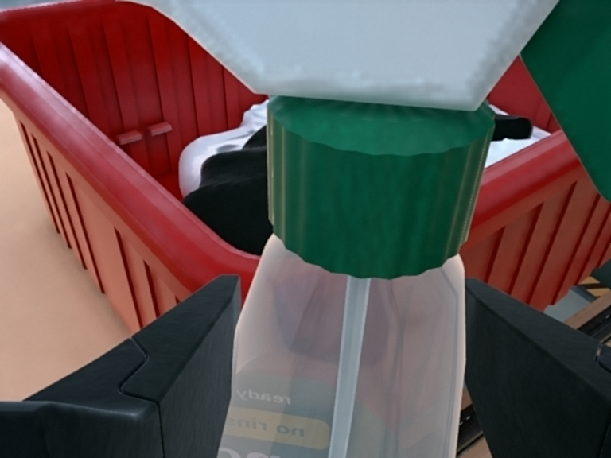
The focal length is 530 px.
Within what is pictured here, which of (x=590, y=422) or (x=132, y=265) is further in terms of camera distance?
(x=132, y=265)

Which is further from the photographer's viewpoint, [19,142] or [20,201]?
[19,142]

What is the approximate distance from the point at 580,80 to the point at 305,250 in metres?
0.040

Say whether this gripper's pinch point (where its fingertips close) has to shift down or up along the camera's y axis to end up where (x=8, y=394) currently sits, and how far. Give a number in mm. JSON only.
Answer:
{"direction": "down", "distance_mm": 102}

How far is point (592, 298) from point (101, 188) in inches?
70.34

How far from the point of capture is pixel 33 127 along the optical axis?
0.984 ft

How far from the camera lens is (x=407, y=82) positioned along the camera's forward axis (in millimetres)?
61

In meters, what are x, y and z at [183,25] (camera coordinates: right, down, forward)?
(-0.015, -0.024, 0.063)

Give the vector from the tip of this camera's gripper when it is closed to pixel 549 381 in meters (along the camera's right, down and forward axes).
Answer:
(0.026, 0.005, -0.039)

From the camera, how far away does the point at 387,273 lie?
2.83 inches

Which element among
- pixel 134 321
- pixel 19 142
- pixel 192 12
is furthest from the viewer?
pixel 19 142

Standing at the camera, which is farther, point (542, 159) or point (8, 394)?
point (8, 394)

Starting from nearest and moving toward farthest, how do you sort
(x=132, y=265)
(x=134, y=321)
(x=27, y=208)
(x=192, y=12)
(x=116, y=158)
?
(x=192, y=12)
(x=116, y=158)
(x=132, y=265)
(x=134, y=321)
(x=27, y=208)

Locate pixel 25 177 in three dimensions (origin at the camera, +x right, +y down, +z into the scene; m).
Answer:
(-0.328, -0.060, 0.619)

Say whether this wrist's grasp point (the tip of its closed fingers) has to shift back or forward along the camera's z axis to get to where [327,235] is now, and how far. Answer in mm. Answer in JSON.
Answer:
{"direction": "back", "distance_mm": 43}

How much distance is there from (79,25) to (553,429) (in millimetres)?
526

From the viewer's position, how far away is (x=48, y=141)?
282 millimetres

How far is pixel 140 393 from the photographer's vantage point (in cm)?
6.2

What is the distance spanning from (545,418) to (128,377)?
0.057 meters

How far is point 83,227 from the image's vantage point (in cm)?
41.9

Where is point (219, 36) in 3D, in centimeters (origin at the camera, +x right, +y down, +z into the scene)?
(-1.0, -2.3, 6.2)

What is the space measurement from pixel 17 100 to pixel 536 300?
391 millimetres

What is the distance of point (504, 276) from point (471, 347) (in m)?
0.261

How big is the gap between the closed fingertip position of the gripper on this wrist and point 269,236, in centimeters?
24.6

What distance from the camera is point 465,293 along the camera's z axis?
0.337 feet

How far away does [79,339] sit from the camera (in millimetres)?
421

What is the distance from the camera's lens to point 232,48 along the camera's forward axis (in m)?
0.062
